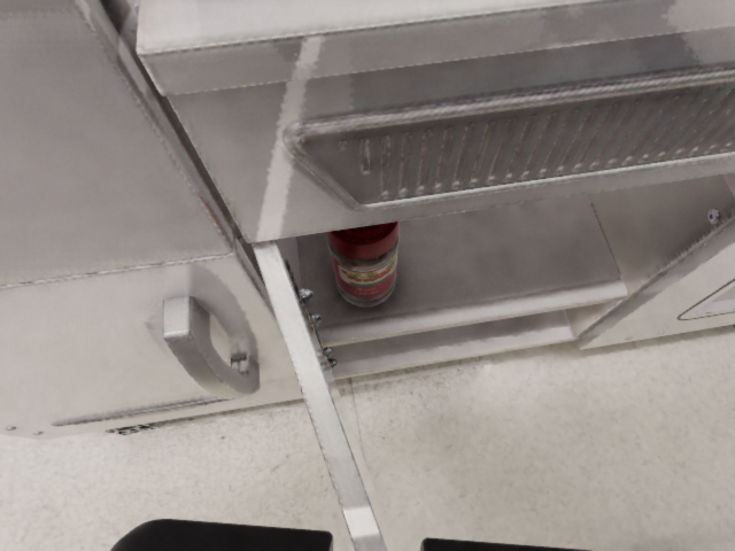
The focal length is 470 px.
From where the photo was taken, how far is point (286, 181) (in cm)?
13.6

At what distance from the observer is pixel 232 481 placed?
0.49 meters

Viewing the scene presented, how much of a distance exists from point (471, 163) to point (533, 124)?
0.02 metres

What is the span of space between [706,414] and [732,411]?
28 millimetres

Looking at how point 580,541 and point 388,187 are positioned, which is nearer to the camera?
point 388,187

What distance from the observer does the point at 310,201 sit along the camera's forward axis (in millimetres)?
147

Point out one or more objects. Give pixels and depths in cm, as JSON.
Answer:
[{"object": "white cabinet door", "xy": [298, 331], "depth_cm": 15.7}, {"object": "red container", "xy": [369, 284], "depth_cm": 29.0}]

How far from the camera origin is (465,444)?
49.6 centimetres

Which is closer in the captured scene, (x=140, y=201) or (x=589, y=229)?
(x=140, y=201)

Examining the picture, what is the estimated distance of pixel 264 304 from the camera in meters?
0.21

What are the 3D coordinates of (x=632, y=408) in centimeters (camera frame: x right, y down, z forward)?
(28.7, 14.4, 50.6)

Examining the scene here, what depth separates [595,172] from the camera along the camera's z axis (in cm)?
15.3

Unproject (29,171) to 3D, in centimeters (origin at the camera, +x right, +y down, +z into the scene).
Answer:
(-8.2, -2.5, 11.7)

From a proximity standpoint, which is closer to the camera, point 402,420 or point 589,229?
point 589,229

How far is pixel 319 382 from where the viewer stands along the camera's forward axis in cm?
15.0

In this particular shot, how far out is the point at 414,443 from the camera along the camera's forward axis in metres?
0.50

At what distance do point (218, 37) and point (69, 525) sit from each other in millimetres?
552

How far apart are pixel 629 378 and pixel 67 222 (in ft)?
1.81
